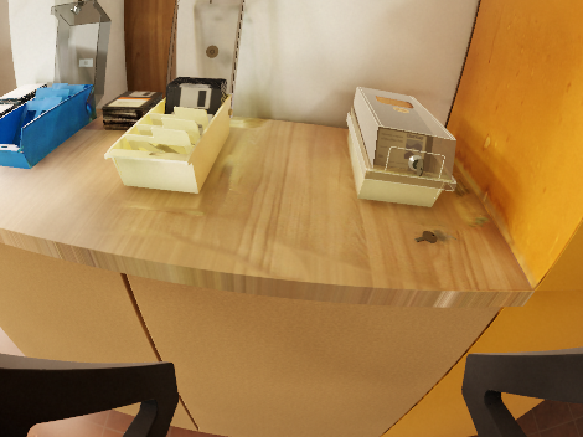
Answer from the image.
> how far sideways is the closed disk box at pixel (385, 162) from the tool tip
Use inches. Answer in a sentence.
The left/right gap between the gripper fingers and the closed disk box at pixel (385, 162) measures 3.3 inches to the right.
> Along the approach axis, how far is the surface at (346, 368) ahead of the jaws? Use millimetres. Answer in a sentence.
Depth-wise, along the approach, the surface at (346, 368) lies in front of the fingers by 390 millimetres.
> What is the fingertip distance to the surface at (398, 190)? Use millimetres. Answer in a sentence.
Right now, the surface at (398, 190) is 377 millimetres from the gripper tips.
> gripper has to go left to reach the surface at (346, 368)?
no
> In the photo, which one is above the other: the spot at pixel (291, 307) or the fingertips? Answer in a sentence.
In the photo, the spot at pixel (291, 307) is above the fingertips.
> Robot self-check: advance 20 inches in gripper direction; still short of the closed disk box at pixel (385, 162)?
no
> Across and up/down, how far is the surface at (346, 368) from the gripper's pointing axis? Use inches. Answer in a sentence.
The sideways and vertical offset from the gripper's axis to the surface at (346, 368) is 1.9 inches to the right and 7.6 inches down.
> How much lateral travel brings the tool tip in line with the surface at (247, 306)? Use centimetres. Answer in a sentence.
To line the gripper up with the surface at (247, 306), it needs to move 8.3 centimetres to the left.
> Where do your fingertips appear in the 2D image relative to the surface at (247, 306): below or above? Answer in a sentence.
In the 2D image, the fingertips are below the surface at (247, 306).
